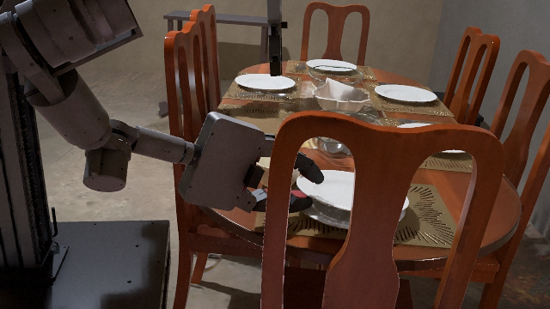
Prompt: Depth-wise, which is further back, the wooden chair seen at column 372, row 263 or the white ceramic serving dish seen at column 326, row 96? Reply in plain English.
Response: Probably the white ceramic serving dish.

Prompt: From where this photo was taken, how far away is the surface at column 125, row 299? Reply in plain English.
Response: It's 135 centimetres away.

Prompt: I'm trying to figure out if the surface at column 196, row 19 or the white plate seen at column 407, row 92 is closer to the camera. Which? Reply in plain English.
Response: The surface at column 196, row 19 is nearer the lens.

Prompt: What's the range from the camera to the surface at column 472, row 56? Reply in plain English.
Response: Depth: 196 centimetres.

